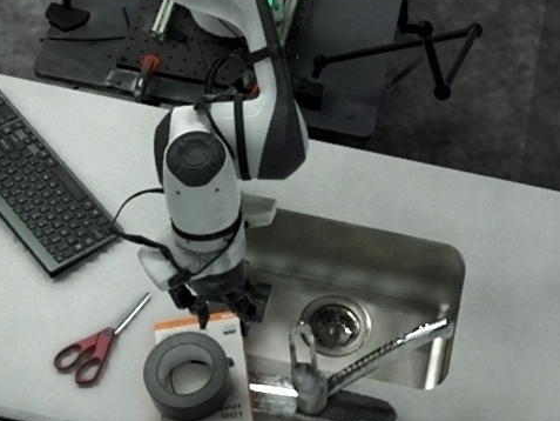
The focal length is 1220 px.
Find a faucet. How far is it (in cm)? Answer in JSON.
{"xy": [396, 349], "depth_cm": 171.7}
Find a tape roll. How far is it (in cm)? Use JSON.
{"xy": [208, 402], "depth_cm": 167.2}
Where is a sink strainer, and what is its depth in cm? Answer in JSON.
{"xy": [336, 335], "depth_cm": 206.4}
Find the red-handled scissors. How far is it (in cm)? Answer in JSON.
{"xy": [89, 342], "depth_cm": 179.2}
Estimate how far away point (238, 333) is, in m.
1.78
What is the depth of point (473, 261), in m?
1.96
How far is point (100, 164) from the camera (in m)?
1.98
